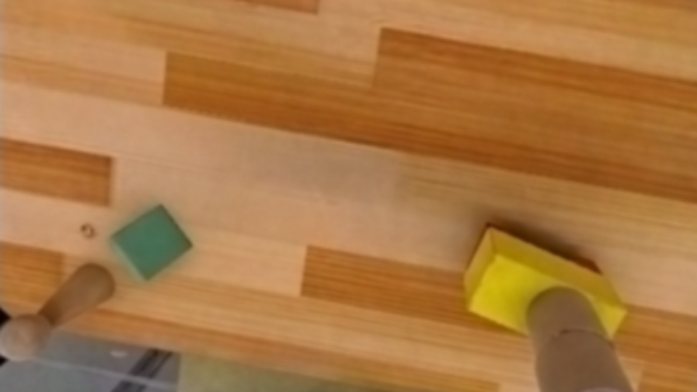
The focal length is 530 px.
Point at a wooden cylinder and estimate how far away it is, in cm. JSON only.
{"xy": [549, 307], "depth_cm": 20.3}
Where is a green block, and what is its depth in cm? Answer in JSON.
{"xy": [146, 235], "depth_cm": 27.3}
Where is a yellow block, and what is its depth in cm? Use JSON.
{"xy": [522, 270], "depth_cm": 21.5}
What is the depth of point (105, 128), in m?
0.274
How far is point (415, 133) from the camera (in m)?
0.266
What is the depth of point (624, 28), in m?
0.250
